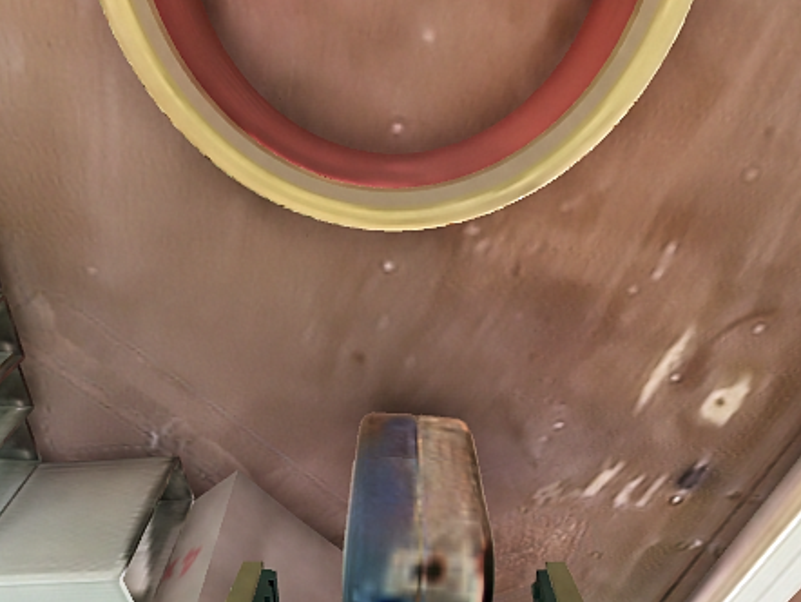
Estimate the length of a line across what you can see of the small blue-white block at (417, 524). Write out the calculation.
True size ≈ 2.8 cm
Edges: (346, 524), (490, 524)
Size in the image = 490 − 346 = 144 px
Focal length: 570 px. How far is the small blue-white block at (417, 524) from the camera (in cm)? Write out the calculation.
Distance = focal length × true size / size in the image = 570 × 2.8 / 144 = 11.1 cm
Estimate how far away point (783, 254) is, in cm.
13.5
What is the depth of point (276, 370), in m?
0.153
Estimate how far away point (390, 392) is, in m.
0.156
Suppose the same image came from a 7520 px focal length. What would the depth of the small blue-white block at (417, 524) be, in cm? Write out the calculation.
Distance = focal length × true size / size in the image = 7520 × 2.8 / 144 = 146.2 cm
